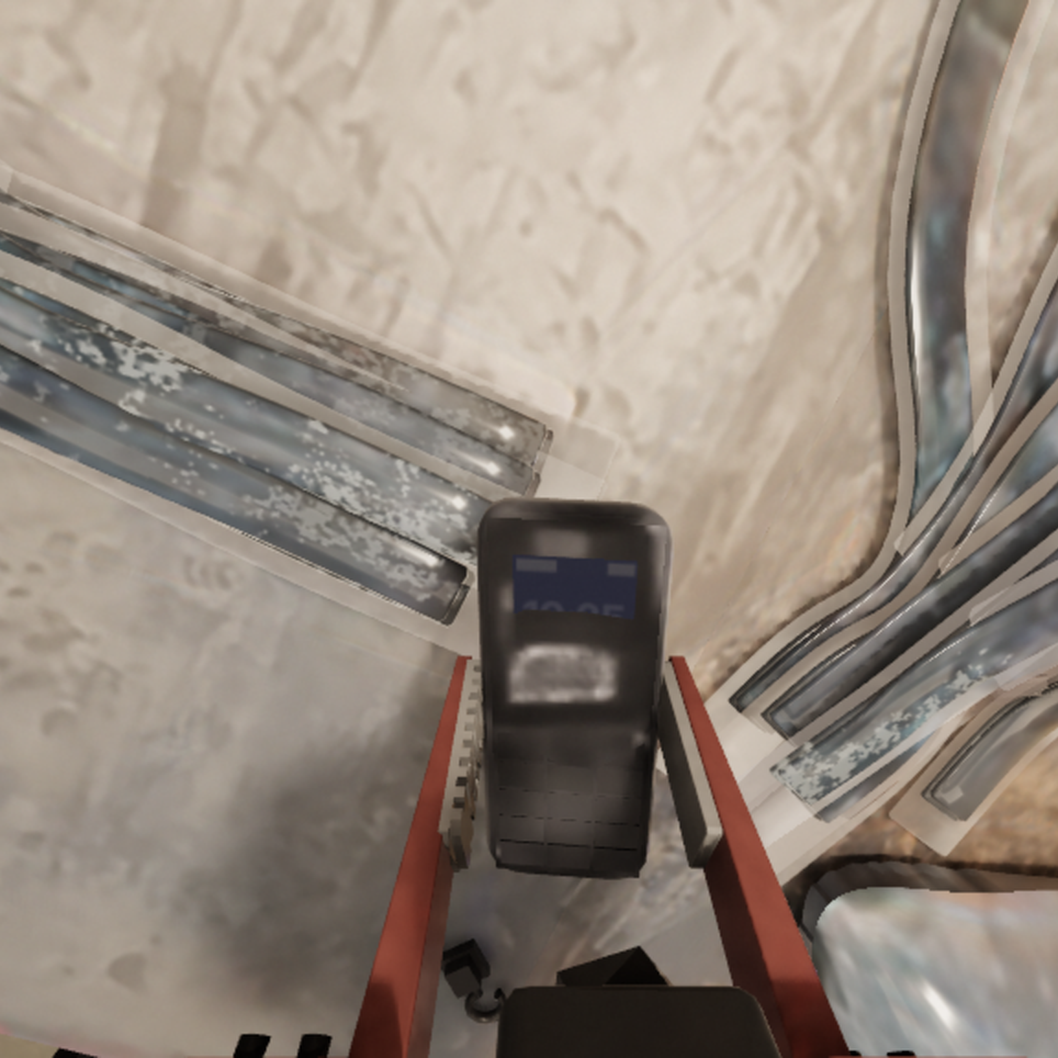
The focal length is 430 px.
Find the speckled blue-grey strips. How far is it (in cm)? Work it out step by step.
Location: (67, 313)
Edges: (130, 413), (173, 330)
Apparent size = √((173 - 130)² + (413 - 330)²) = 93 px
Real size ≈ 3.1 cm
Depth = focal length · real size / apparent size = 430 · 3.1 / 93 = 14.3 cm
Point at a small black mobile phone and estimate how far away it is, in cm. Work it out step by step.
Location: (597, 621)
Edges: (481, 683), (660, 693)
Apparent size = √((660 - 481)² + (693 - 683)²) = 179 px
Real size ≈ 4.6 cm
Depth = focal length · real size / apparent size = 430 · 4.6 / 179 = 11.1 cm
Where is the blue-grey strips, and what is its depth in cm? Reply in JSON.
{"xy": [1000, 636], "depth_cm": 16.5}
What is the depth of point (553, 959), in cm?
21.1
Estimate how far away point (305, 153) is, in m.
0.153
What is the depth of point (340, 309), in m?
0.162
